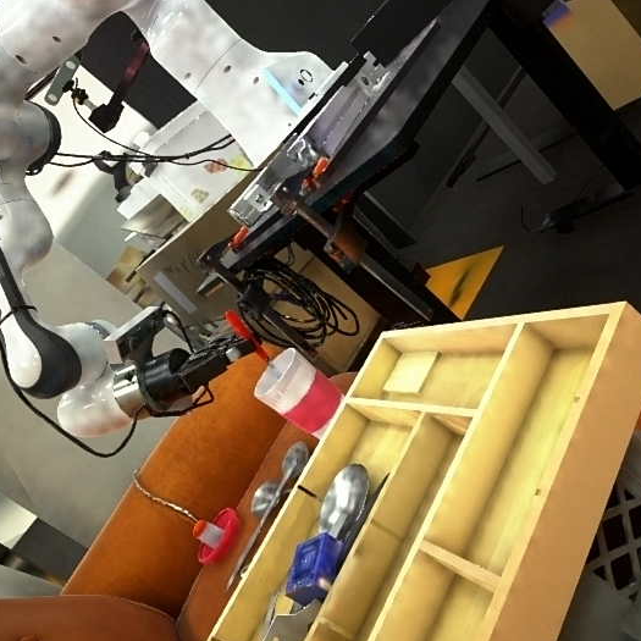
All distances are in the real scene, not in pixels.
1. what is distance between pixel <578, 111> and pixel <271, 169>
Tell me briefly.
That's roughly 86.0cm.
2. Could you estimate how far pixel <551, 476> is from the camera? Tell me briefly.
30.9cm.
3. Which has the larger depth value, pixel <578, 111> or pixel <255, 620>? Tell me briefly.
Pixel <578, 111> is the more distant one.
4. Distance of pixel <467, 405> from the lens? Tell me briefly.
Its depth is about 47.0cm.
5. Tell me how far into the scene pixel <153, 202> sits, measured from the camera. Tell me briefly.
Its depth is about 215.9cm.
